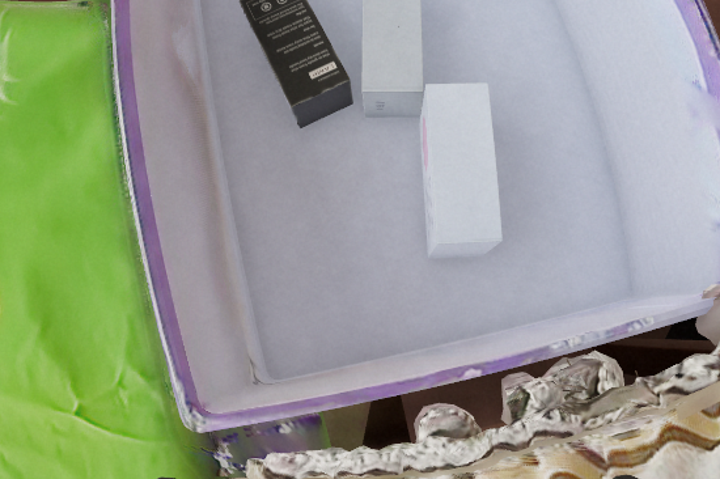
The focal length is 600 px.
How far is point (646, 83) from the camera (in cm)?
28.6
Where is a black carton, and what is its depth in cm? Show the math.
Pixel: (288, 56)
Edges: (269, 65), (327, 36)
Size in pixels = √((327 − 269)² + (65 − 36)²) = 65 px
Real size ≈ 3.7 cm
Distance from the camera = focal length × real size ÷ size in pixels = 600 × 3.7 ÷ 65 = 34.2 cm
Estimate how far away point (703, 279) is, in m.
0.263
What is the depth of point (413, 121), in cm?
36.0
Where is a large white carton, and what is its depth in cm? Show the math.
Pixel: (466, 138)
Edges: (454, 83), (465, 256)
Size in pixels = √((465 − 454)² + (256 − 83)²) = 173 px
Real size ≈ 9.3 cm
Distance from the camera = focal length × real size ÷ size in pixels = 600 × 9.3 ÷ 173 = 32.3 cm
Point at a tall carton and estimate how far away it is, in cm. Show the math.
Pixel: (397, 51)
Edges: (362, 45), (421, 45)
Size in pixels = 421 − 362 = 59 px
Real size ≈ 3.3 cm
Distance from the camera = focal length × real size ÷ size in pixels = 600 × 3.3 ÷ 59 = 33.6 cm
